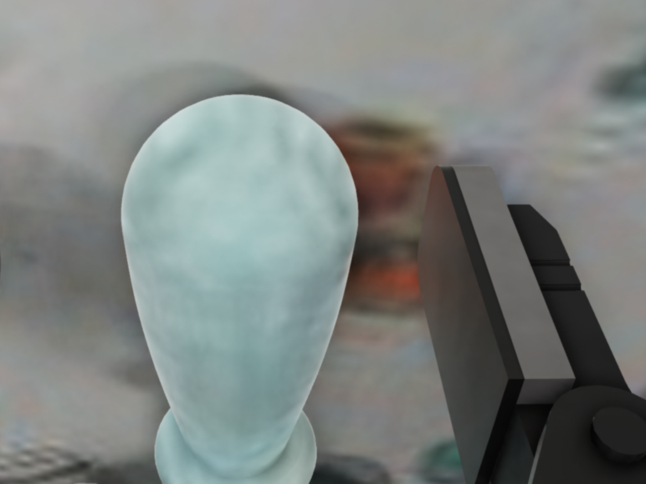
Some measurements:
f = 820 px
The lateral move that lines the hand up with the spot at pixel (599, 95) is 2 inches right.
